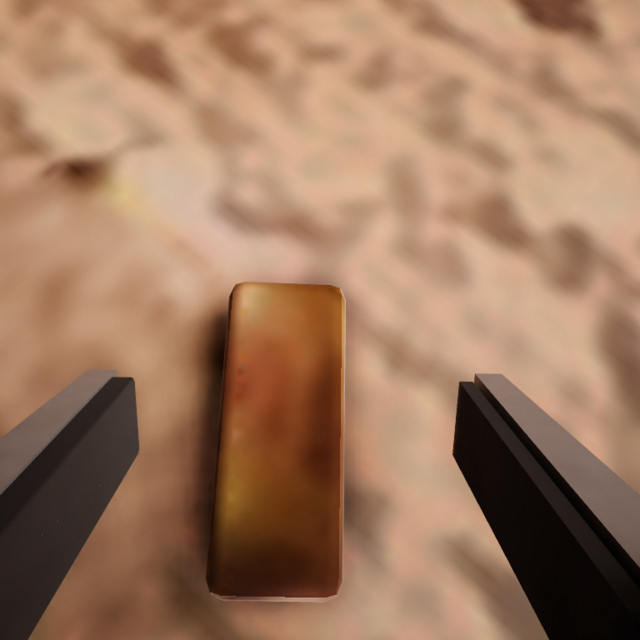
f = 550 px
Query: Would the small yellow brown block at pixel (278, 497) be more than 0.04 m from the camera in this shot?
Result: yes
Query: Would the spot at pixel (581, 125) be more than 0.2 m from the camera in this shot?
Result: no
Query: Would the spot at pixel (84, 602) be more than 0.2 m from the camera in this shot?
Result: no
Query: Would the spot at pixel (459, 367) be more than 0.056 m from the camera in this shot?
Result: yes
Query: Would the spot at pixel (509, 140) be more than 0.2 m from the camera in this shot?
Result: no
